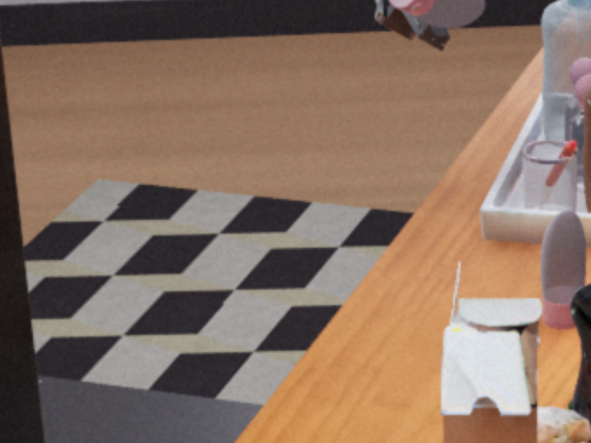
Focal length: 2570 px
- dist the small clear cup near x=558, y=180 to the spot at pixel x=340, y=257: 1.79 meters.
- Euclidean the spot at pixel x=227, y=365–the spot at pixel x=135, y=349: 0.14 meters.
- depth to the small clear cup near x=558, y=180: 1.99 meters.
